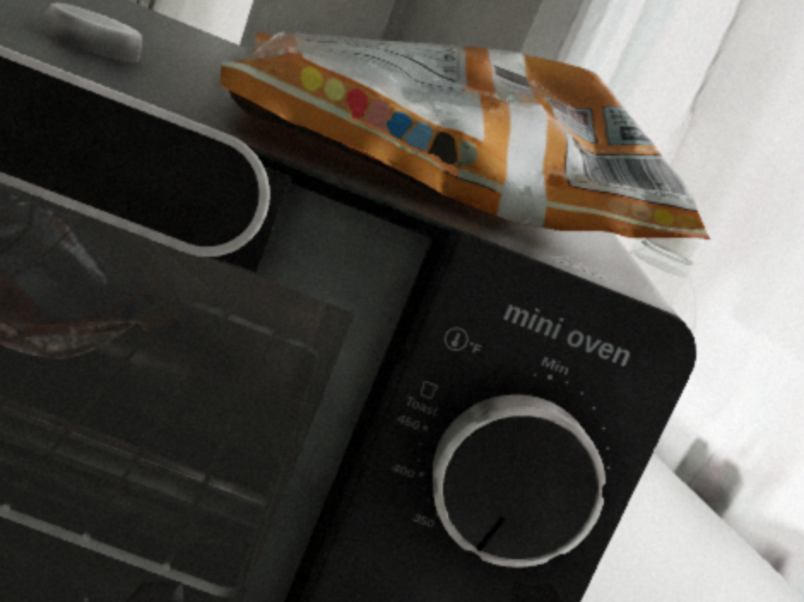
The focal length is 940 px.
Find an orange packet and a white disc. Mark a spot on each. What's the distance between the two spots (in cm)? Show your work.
Orange packet: pixel (486, 112), depth: about 26.3 cm
White disc: pixel (64, 24), depth: about 26.2 cm
Gap in the image plane: about 12.0 cm
Depth gap = 26.3 - 26.2 = 0.1 cm
Total distance = sqrt(gap in the image plane^2 + depth gap^2) = sqrt(12.0^2 + 0.1^2) = 12.0 cm
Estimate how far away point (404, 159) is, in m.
0.245
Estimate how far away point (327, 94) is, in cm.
23.9
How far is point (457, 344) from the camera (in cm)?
23.8
